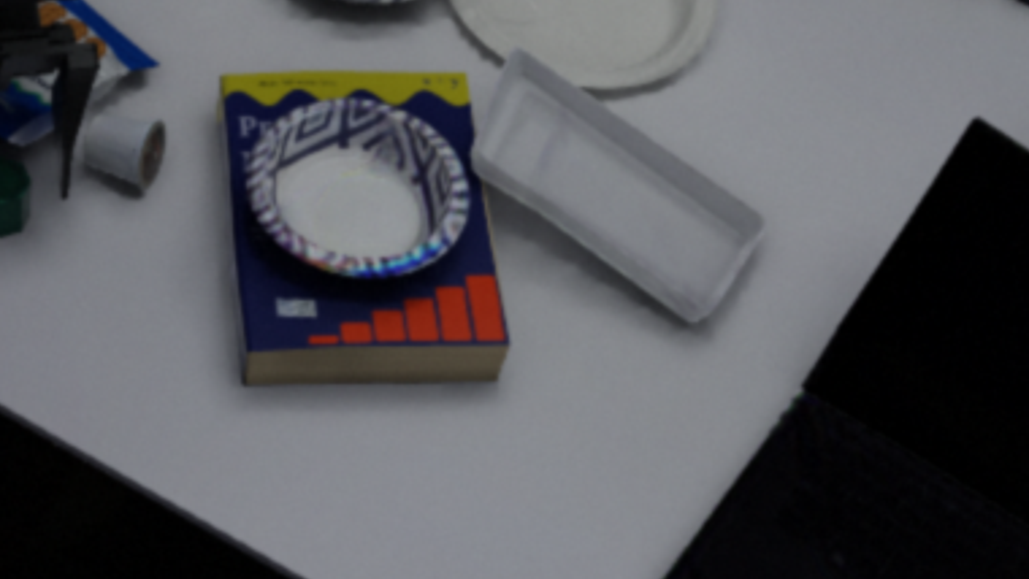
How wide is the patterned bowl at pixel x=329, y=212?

Measured across, the patterned bowl at pixel x=329, y=212 comes to 0.15 m.

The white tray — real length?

At full length, the white tray measures close to 0.22 m.

